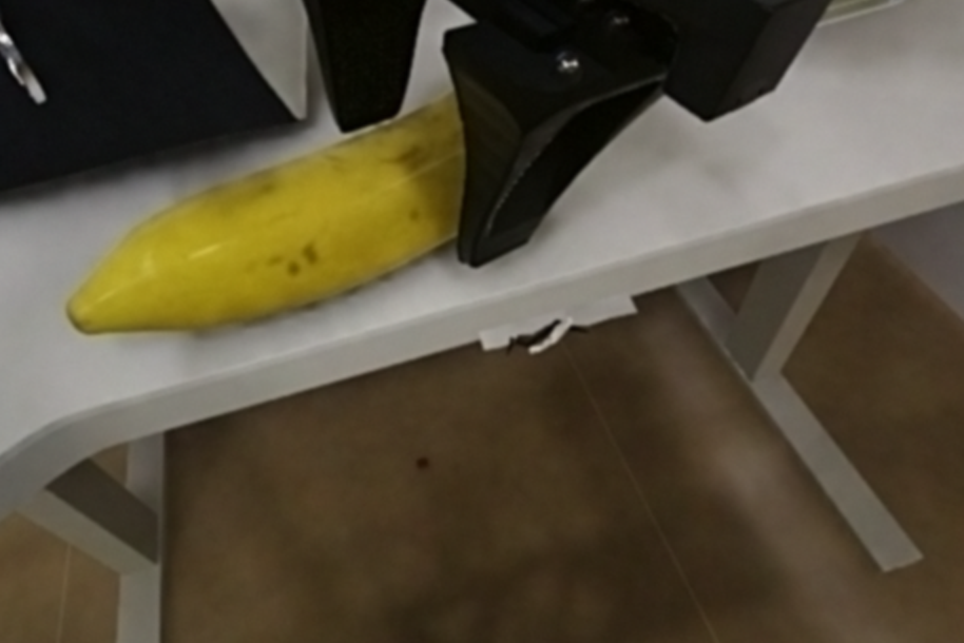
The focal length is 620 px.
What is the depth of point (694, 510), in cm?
86.3
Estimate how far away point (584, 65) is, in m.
0.11
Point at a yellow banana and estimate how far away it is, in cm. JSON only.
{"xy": [202, 271], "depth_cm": 14.7}
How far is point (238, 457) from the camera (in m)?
0.99
